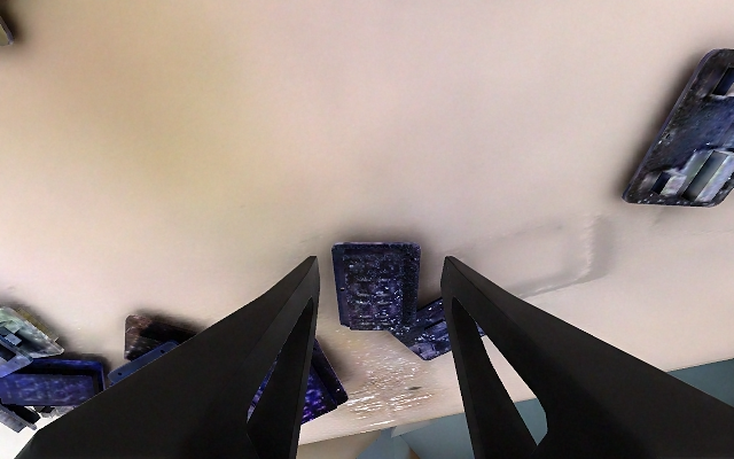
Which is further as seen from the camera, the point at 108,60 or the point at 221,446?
the point at 108,60

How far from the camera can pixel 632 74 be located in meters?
0.081

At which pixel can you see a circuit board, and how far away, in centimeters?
(158, 333), 13.5 centimeters

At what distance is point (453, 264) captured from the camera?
94 mm

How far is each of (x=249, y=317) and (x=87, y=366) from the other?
156mm

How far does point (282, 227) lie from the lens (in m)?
0.109

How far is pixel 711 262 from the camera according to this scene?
0.385 ft

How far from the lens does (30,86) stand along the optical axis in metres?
0.083

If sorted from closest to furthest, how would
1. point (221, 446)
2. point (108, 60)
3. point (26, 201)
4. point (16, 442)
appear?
point (221, 446) → point (108, 60) → point (26, 201) → point (16, 442)

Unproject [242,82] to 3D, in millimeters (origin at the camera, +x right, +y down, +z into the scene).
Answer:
(-35, -42, 83)

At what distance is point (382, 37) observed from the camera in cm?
7.7

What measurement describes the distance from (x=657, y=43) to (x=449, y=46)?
0.180 feet

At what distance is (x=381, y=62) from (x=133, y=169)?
0.286 ft

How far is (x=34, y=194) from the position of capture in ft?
0.335

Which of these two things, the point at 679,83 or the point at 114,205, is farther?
the point at 114,205

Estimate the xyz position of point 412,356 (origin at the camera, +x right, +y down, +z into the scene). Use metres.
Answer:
(0.024, 0.066, 0.153)

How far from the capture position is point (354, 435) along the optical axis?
3.566 feet

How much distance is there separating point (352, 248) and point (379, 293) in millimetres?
21
